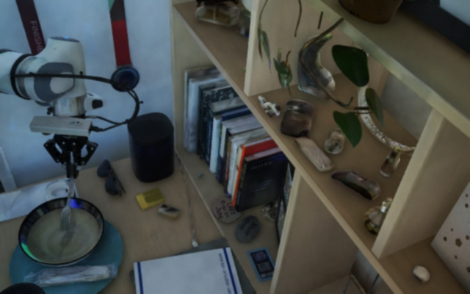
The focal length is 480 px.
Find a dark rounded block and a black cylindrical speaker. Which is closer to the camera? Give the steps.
Dark rounded block: at (294, 117), depth ≈ 84.9 cm
Black cylindrical speaker: at (147, 154), depth ≈ 131.6 cm
Comparison: 84.9 < 131.6
Answer: dark rounded block
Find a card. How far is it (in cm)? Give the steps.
Position in the image: (256, 256)
Edge pixels: (253, 267), (272, 259)
Apparent size = sqrt((272 - 253)^2 + (267 - 259)^2) = 21 px
True size ≈ 5.3 cm
Distance from the camera = focal length * true size / apparent size = 480 * 5.3 / 21 = 121.1 cm
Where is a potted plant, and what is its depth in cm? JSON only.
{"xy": [346, 121], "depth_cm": 59.4}
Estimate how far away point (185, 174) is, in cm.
143.0
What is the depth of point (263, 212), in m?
1.297
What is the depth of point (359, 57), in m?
0.554
